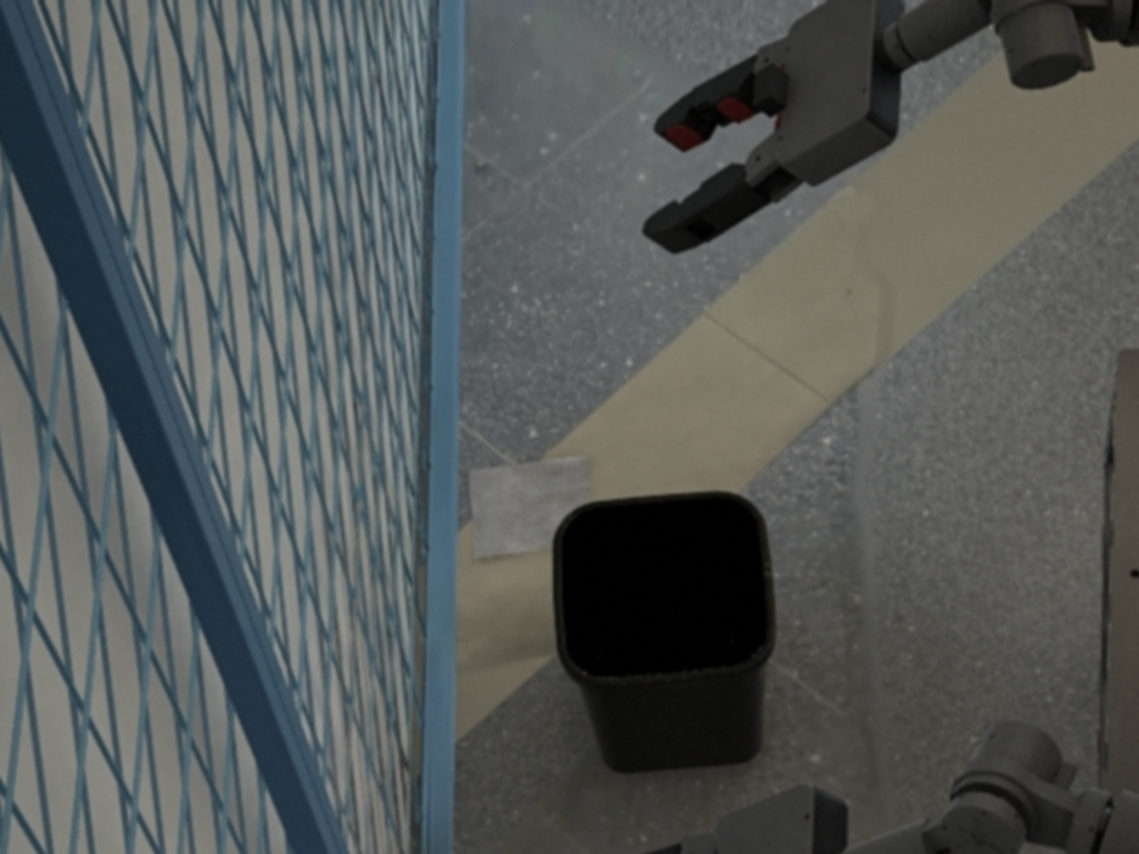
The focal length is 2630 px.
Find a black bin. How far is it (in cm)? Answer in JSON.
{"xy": [690, 685], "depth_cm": 258.7}
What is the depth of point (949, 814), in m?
1.97
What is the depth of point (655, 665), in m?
2.85
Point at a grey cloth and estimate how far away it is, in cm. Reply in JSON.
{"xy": [499, 496], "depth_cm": 298.4}
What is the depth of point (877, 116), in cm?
238.6
